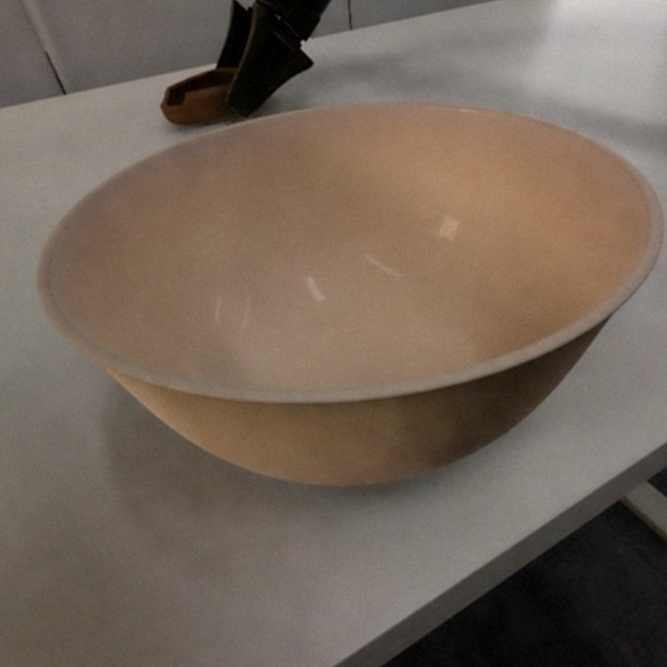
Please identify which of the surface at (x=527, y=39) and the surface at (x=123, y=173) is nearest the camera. the surface at (x=123, y=173)
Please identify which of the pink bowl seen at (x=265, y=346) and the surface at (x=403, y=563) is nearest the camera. the surface at (x=403, y=563)
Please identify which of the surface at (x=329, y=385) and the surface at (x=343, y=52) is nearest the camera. the surface at (x=329, y=385)
